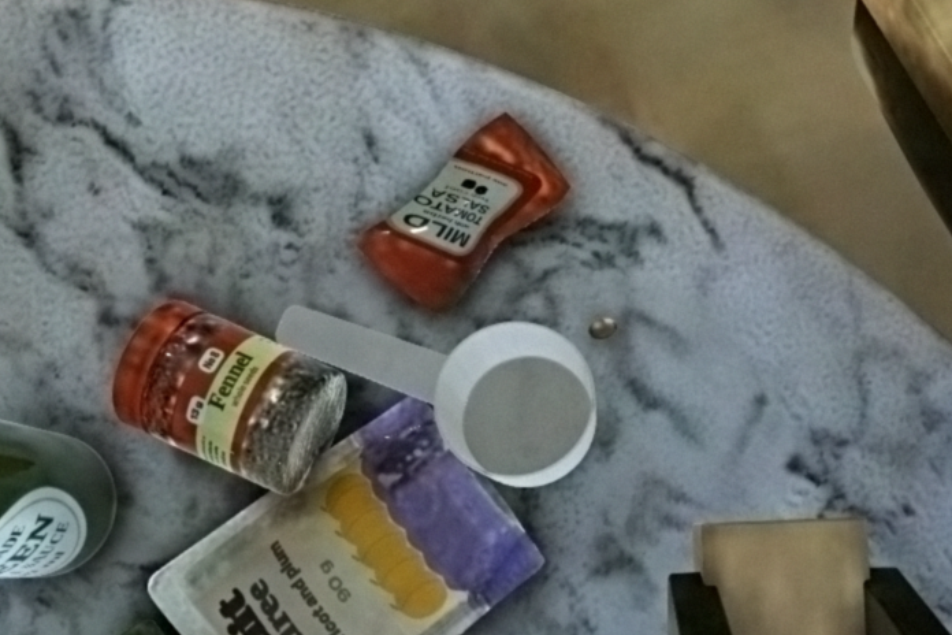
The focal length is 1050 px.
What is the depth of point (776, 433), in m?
0.357
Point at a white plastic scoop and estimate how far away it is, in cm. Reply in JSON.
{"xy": [528, 415], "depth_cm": 35.6}
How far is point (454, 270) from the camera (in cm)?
35.6
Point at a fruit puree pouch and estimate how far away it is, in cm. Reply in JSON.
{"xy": [260, 601], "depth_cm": 33.3}
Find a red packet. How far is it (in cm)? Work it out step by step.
Position in the image: (501, 201)
Endpoints: (394, 283), (536, 141)
Apparent size = √((536 − 394)² + (283 − 141)²) = 201 px
Actual size ≈ 6.9 cm
Distance from the camera = focal length × actual size / apparent size = 1050 × 6.9 / 201 = 36.0 cm
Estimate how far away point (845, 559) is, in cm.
15.9
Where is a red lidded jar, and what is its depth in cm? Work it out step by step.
Position in the image: (274, 423)
Endpoints: (154, 363), (332, 442)
Apparent size = √((332 − 154)² + (442 − 363)²) = 195 px
Actual size ≈ 6.1 cm
Distance from the camera = focal length × actual size / apparent size = 1050 × 6.1 / 195 = 32.8 cm
